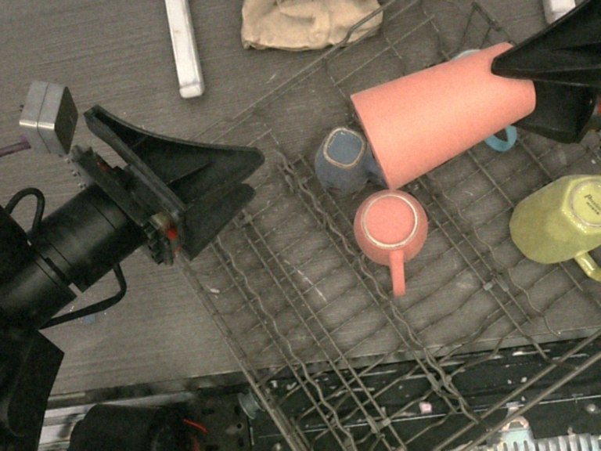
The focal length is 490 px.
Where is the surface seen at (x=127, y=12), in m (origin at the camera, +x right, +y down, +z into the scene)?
(-0.251, -0.308, 0.715)

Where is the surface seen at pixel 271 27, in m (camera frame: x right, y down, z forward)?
(-0.039, -0.265, 0.660)

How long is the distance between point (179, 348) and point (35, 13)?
539mm

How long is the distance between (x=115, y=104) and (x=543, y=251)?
1.900 ft

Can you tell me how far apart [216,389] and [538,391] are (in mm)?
374

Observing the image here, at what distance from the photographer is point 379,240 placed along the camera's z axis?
1.629ft

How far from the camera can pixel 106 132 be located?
0.33 meters

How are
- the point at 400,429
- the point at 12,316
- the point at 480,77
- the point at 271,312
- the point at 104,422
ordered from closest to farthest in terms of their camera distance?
the point at 12,316
the point at 480,77
the point at 104,422
the point at 400,429
the point at 271,312

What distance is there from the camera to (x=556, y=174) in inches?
23.38

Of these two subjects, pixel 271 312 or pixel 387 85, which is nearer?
pixel 387 85

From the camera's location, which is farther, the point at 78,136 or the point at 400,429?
the point at 78,136

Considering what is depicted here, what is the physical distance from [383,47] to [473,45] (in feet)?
0.38

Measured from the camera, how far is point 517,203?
599 mm

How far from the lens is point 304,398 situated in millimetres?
589

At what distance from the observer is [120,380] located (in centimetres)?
62.1

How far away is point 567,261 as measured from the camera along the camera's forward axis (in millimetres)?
575

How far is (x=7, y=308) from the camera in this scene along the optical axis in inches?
12.10
